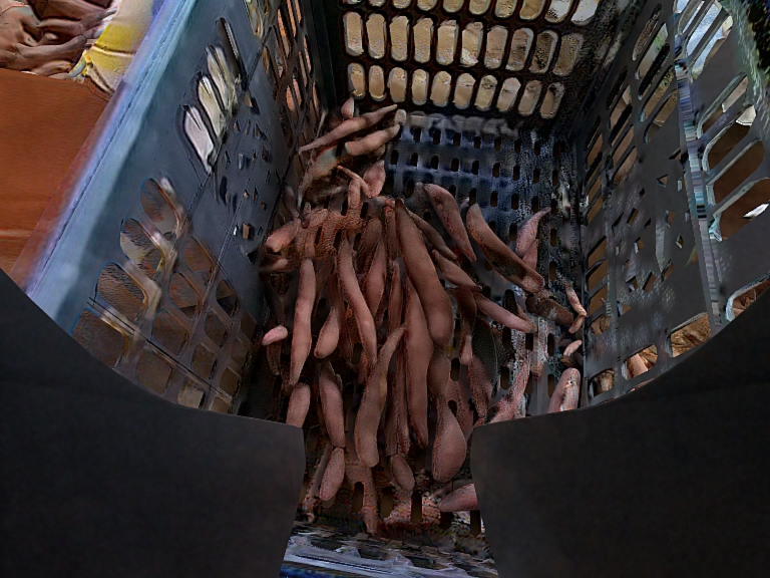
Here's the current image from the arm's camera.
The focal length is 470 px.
Is the reddish roots at pixel (473, 332) on the left or right of the gripper as seen in the photo?
Right
does the gripper need to shift left to line up with the spot at pixel (534, 334)
No
Tell me which way, left or right, the TCP should go for the root at pixel (439, 329).
Right
Where is the spot at pixel (681, 306) left-right relative to the gripper fingers, and how far?
0.182 metres right
In this picture, the spot at pixel (1, 242) is left of the gripper or right?
Left
Determine if the end effector, advanced 0.5 metres along its pointing direction, would still be short of the reddish roots at pixel (473, 332).
No
Going 0.1 metres along the direction the fingers point: short of the root at pixel (439, 329) still?
Yes
